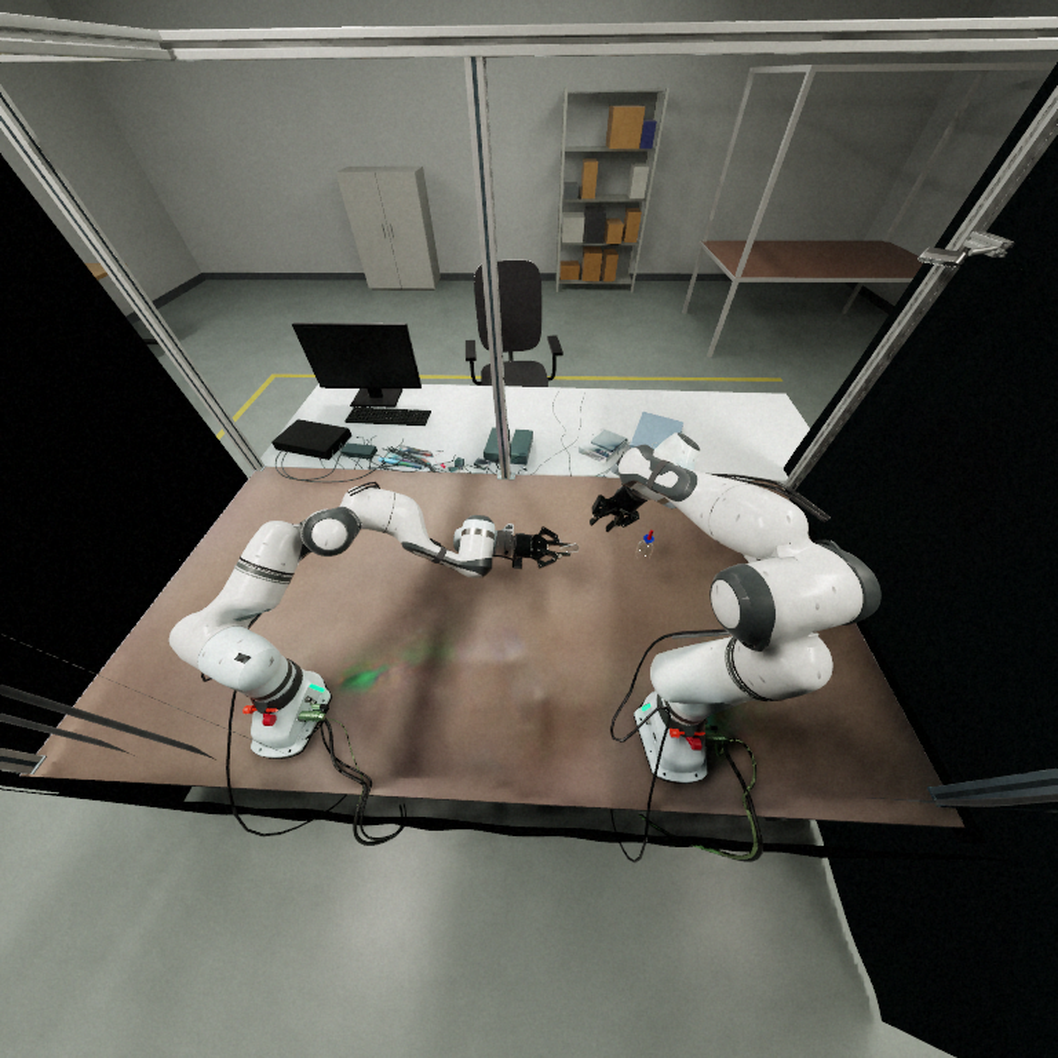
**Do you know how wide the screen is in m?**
0.55 m.

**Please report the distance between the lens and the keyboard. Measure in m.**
2.01 m.

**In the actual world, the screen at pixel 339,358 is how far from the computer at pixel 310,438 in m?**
0.45 m.

